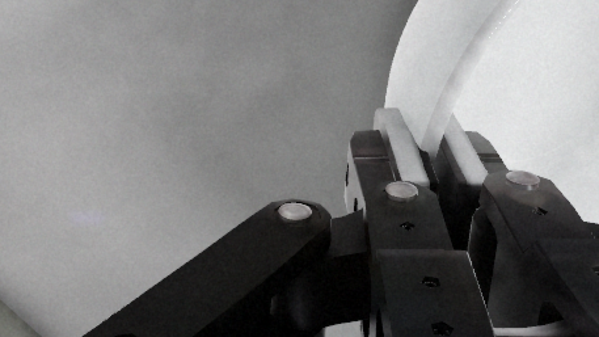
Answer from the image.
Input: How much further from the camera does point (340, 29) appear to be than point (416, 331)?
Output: 12.7 cm.
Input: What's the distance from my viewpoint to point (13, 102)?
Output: I'd say 20.6 cm.
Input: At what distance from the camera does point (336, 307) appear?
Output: Roughly 12.1 cm.
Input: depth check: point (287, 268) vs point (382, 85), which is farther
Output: Farther: point (382, 85)
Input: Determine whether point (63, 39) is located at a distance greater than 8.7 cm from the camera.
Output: Yes.
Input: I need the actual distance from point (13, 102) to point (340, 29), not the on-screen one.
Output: Somewhere around 9.5 cm.
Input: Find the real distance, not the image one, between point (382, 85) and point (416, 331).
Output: My estimate is 14.7 cm.
